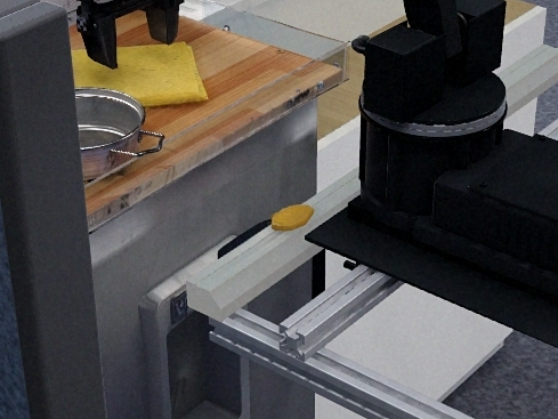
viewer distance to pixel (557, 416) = 165.5 cm
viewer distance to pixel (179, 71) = 109.4 cm
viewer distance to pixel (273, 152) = 111.1 cm
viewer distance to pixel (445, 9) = 82.8 cm
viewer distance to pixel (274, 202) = 113.7 cm
